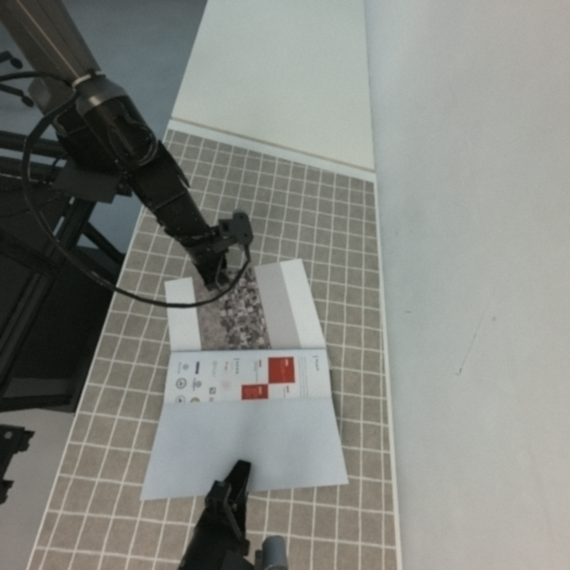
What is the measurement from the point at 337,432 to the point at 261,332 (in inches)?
8.57

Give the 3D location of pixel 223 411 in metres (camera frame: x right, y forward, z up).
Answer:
(-0.104, 0.444, -0.214)

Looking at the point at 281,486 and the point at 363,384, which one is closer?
the point at 281,486

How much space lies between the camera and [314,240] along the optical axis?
2.006 ft

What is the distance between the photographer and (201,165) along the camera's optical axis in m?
0.652

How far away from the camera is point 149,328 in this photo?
504mm

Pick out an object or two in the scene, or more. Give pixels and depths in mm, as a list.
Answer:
- white booklet [204,392]: 458 mm

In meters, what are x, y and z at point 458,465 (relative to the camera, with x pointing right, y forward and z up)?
(0.218, 0.333, -0.227)

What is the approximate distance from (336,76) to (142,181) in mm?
815

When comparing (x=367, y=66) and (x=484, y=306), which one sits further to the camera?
(x=367, y=66)

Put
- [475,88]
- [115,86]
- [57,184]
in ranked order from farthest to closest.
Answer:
1. [57,184]
2. [475,88]
3. [115,86]

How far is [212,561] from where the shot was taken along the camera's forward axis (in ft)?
0.894

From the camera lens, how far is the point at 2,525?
0.936 m

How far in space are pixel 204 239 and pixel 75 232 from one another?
39.3 cm

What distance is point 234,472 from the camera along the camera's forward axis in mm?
373

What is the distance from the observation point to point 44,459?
1014mm

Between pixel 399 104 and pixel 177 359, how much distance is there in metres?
0.731

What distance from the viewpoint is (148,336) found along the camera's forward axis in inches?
19.65
